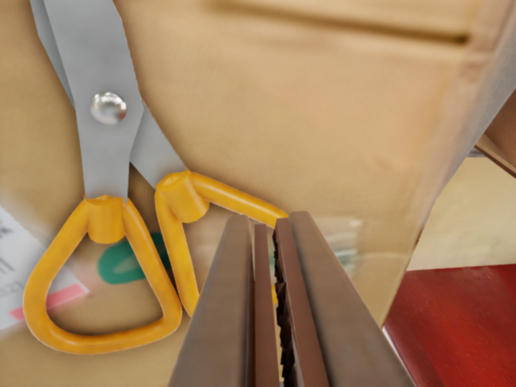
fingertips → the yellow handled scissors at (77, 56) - 7.9 cm.
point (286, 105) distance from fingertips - 7.9 cm.
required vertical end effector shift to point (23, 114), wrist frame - 2.6 cm up.
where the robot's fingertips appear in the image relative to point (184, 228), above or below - Below.
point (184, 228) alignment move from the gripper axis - 2.9 cm left, 1.7 cm down.
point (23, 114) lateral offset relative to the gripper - 6.9 cm left.
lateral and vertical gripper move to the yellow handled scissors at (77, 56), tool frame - 4.8 cm left, 4.1 cm up.
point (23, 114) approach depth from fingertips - 5.7 cm.
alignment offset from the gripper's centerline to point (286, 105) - 0.7 cm right, 2.8 cm up.
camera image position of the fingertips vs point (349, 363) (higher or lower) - Higher.
